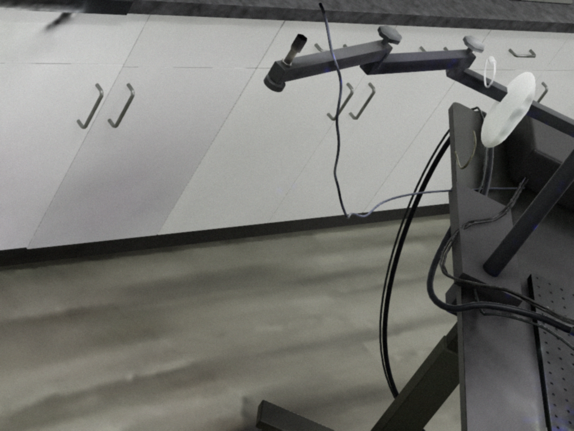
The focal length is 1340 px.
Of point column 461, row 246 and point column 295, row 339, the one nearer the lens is point column 461, row 246.
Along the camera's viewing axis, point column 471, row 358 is 2.12 m out.
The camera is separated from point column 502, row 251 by 2.26 m.
